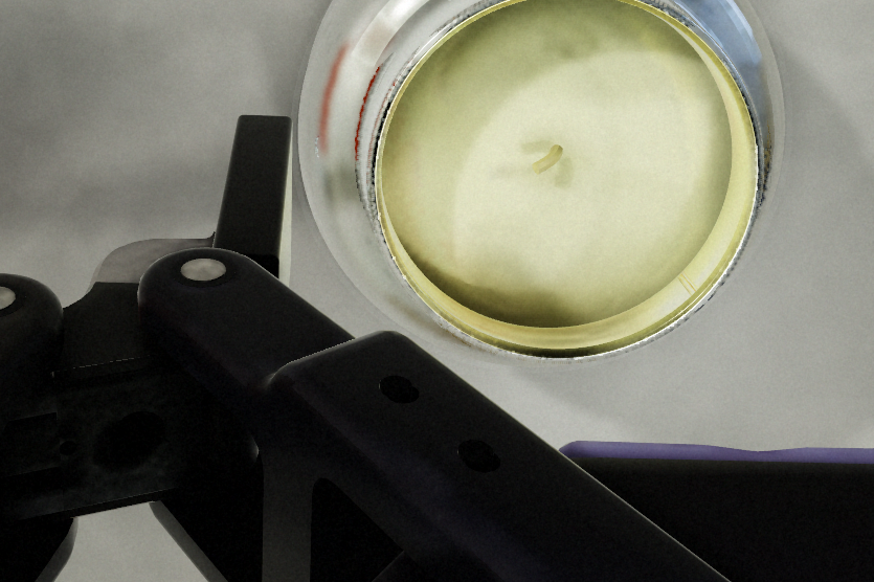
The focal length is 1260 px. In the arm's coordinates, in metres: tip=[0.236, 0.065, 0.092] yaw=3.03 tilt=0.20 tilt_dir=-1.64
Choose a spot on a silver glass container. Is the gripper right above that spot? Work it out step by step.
Silver glass container: pixel (559, 53)
Going straight down, the gripper lands at: (558, 121)
Gap right in the picture: about 0.000 m
Gap up in the picture: about 0.010 m
Picture right, in the arm's axes = (cos(yaw), sin(yaw)) = (cos(3.03), sin(3.03)) = (-0.994, 0.111)
Picture up, in the arm's axes = (-sin(yaw), cos(yaw)) = (-0.111, -0.994)
Move = gap right * picture right + gap up * picture up = 0.000 * (-0.994, 0.111) + 0.010 * (-0.111, -0.994) = (-0.001, -0.010) m
Goal = tip + move = (0.236, 0.065) + (-0.001, -0.010) = (0.235, 0.055) m
Length of the move = sqrt((-0.001)^2 + (-0.010)^2) = 0.010 m
Lined up (within 0.02 m)? 0.010 < 0.02, so yes
